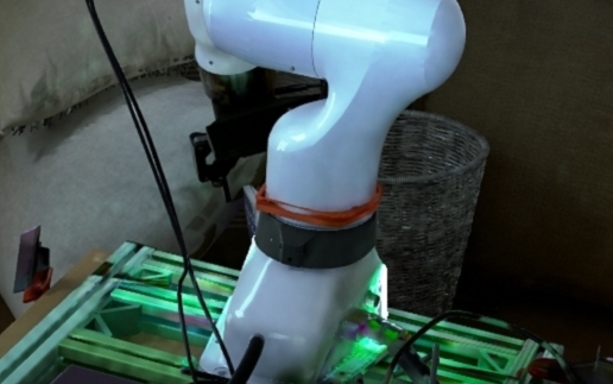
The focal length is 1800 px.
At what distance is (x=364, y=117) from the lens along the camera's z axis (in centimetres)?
169.8

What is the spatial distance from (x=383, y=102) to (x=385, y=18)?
0.278 feet

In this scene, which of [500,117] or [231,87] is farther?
[500,117]

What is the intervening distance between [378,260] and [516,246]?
72.5 cm

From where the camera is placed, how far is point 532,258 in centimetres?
249.8

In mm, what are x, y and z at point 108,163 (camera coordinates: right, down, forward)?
(-259, -37, 2366)

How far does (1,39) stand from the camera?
2429 mm

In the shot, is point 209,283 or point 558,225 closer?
point 209,283

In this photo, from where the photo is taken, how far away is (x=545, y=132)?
8.187ft

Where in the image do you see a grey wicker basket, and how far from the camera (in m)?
(466,205), 2.347 m

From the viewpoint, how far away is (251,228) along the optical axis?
2.38 metres

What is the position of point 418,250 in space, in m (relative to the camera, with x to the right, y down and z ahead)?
(0.144, 0.075, 2.312)

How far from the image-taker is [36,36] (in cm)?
240.3

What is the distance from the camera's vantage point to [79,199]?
2353 mm

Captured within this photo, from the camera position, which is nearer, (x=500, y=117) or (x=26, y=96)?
(x=26, y=96)

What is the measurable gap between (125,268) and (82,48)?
514 millimetres

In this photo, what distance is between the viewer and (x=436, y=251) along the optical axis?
2330 mm

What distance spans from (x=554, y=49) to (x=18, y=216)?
77.1 centimetres
